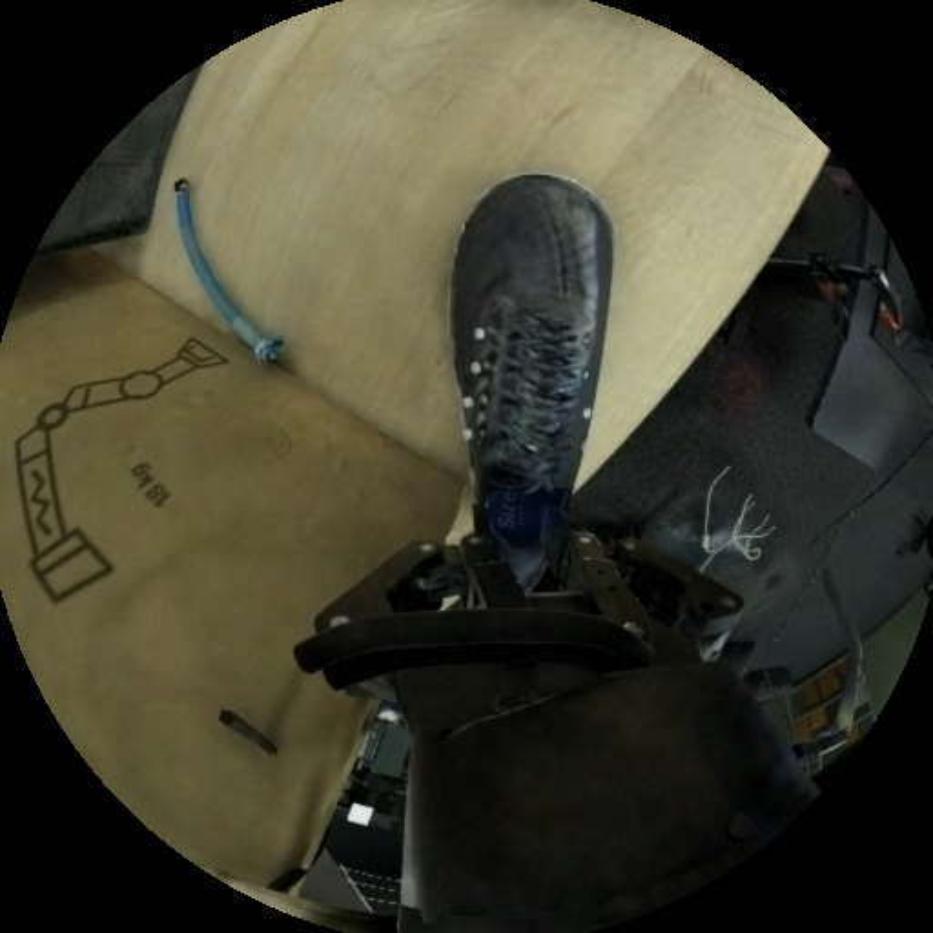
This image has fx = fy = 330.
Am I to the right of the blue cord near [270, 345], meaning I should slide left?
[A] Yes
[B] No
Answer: [A]
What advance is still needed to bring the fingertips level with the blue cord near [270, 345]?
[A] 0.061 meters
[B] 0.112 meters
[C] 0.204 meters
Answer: [A]
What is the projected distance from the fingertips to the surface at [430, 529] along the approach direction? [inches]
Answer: 0.7 inches.
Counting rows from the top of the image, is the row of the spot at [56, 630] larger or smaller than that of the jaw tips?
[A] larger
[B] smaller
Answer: [A]
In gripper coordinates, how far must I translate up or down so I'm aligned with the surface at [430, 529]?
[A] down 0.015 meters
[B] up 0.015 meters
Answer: [A]
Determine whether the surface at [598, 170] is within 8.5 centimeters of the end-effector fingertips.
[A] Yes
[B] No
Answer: [B]
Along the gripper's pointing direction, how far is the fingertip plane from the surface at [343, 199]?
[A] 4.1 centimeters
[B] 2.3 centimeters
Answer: [A]
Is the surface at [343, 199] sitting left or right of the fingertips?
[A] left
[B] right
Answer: [A]
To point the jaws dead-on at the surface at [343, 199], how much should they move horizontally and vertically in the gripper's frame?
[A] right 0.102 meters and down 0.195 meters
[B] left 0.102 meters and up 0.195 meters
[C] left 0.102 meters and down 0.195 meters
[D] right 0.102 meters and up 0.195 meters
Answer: [B]
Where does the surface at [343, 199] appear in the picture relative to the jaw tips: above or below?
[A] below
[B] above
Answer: [B]
